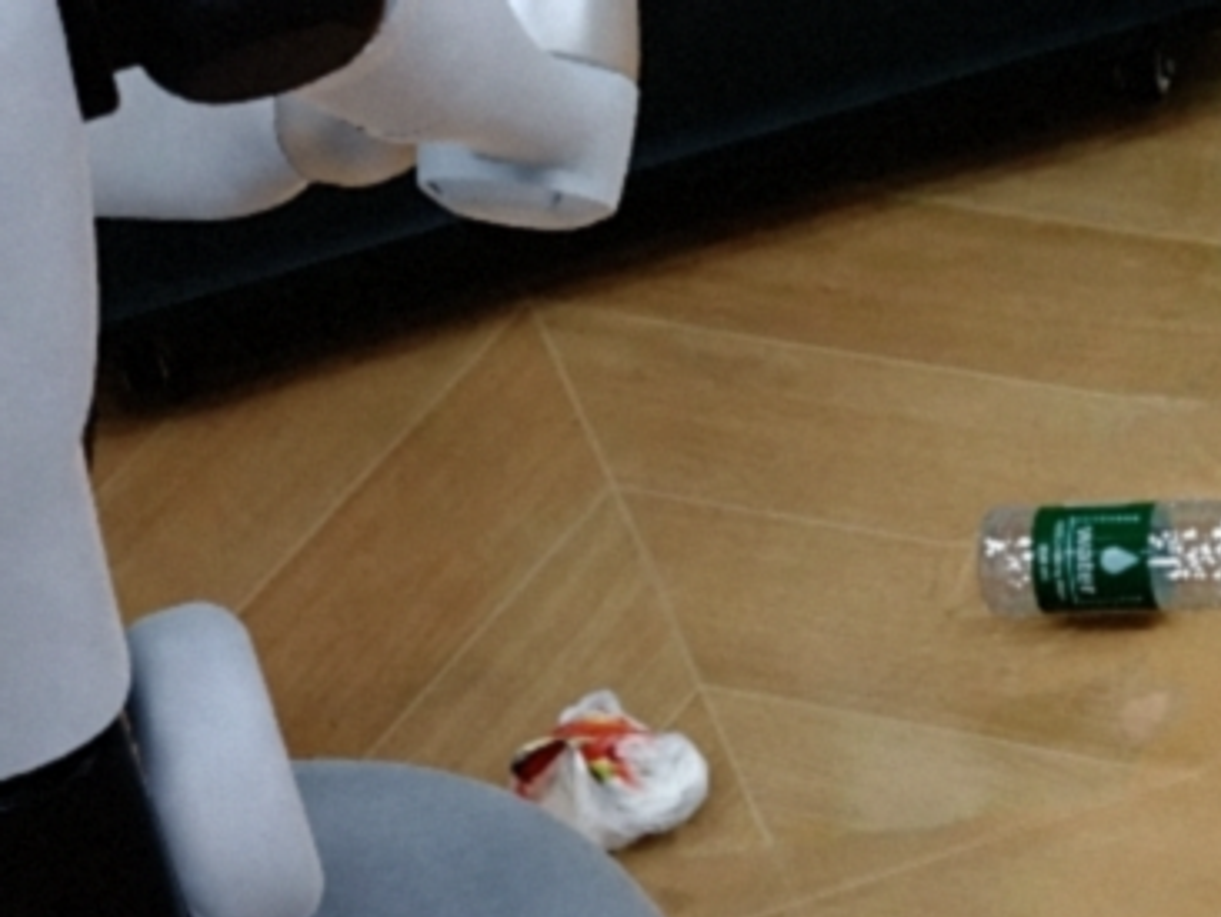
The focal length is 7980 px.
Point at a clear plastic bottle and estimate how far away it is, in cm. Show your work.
Pixel: (1192, 535)
Opposite edges: (1137, 500), (1142, 612)
Size in pixels = sqrt((1142 - 1137)^2 + (612 - 500)^2) = 112 px
Physical size ≈ 5.6 cm
Distance = focal length * physical size / size in pixels = 7980 * 5.6 / 112 = 399.0 cm
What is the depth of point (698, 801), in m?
3.950
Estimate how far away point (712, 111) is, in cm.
431.0
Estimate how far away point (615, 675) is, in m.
4.060
